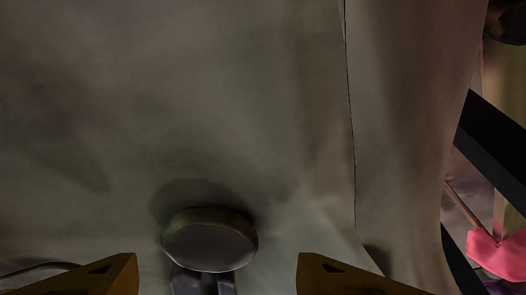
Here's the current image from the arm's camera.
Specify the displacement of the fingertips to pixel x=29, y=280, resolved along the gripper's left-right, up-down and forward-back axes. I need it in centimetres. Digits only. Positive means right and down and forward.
-7.7, +3.0, +2.1
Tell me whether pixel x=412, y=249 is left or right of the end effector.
right
